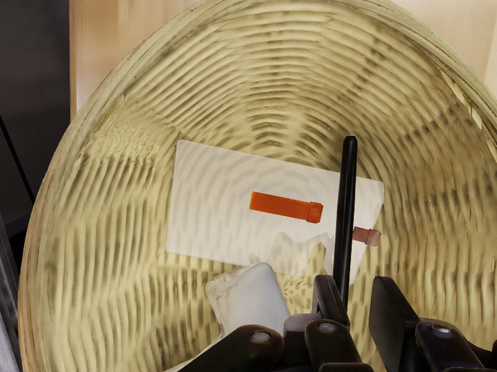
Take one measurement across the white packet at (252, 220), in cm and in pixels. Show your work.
Physical span ~ 4.9 cm
Edge pixels: (244, 266), (264, 156)
Span in pixels = sqrt((264 - 244)**2 + (266 - 156)**2) = 112 px
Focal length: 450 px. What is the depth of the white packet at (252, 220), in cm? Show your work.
Depth = focal length * physical span / span in pixels = 450 * 4.9 / 112 = 19.7 cm
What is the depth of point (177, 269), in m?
0.203
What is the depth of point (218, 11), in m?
0.126
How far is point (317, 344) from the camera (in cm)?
11.2
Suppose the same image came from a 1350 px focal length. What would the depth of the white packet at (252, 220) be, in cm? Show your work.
Depth = focal length * physical span / span in pixels = 1350 * 4.9 / 112 = 59.1 cm
